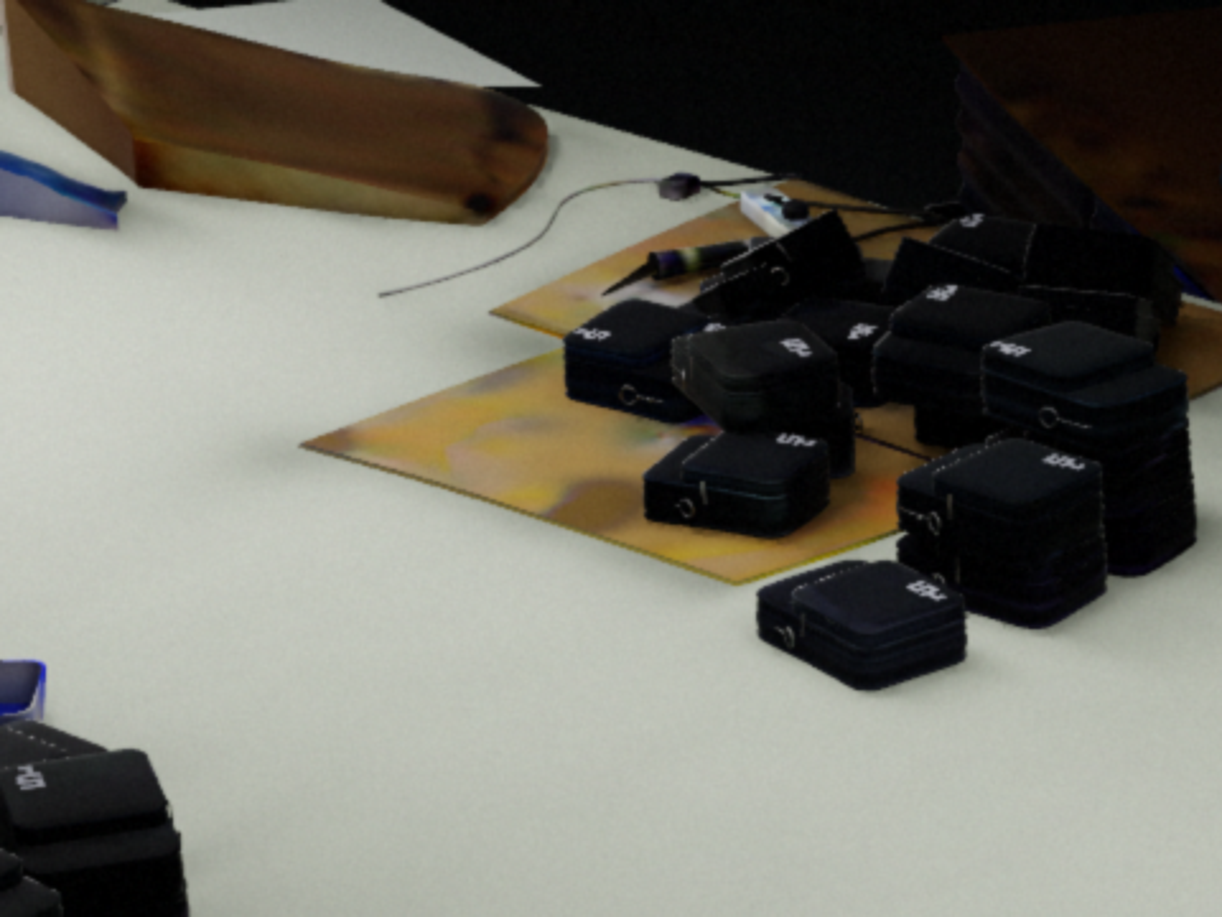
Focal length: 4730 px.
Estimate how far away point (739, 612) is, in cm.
458.8
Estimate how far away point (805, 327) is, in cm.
490.9
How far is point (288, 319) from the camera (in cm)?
532.7
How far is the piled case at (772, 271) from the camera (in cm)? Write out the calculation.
Real size ≈ 7.2 cm
Edge pixels: (759, 244), (788, 303)
Size in the image = sqrt((788 - 759)^2 + (303 - 244)^2) = 66 px
Distance = focal length * real size / size in the image = 4730 * 7.2 / 66 = 516.0 cm
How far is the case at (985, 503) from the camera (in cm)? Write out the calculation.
Real size ≈ 20.0 cm
Edge pixels: (896, 503), (1102, 503)
Size in the image = 1102 - 896 = 206 px
Distance = focal length * real size / size in the image = 4730 * 20.0 / 206 = 459.2 cm
